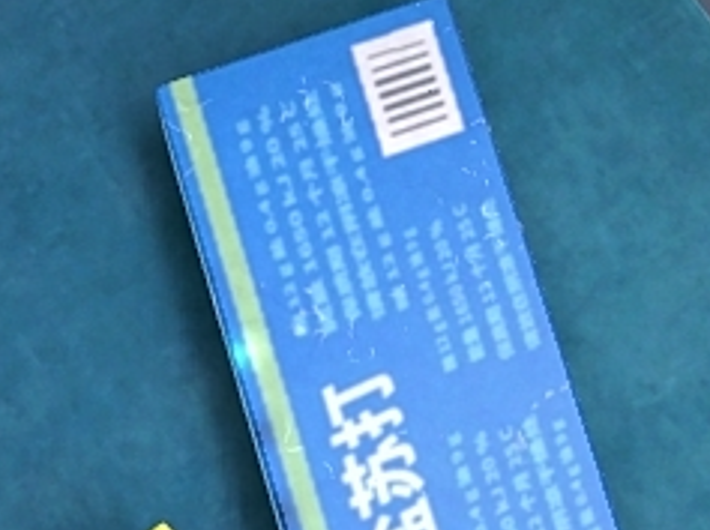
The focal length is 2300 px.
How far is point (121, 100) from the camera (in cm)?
79.7
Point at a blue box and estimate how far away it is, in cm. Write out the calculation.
Location: (423, 315)
Endpoints: (246, 417), (551, 318)
Apparent size = √((551 - 246)² + (417 - 318)²) = 321 px
Real size ≈ 10.1 cm
Depth = focal length × real size / apparent size = 2300 × 10.1 / 321 = 72.4 cm
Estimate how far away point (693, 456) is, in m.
0.756
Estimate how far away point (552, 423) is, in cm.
71.7
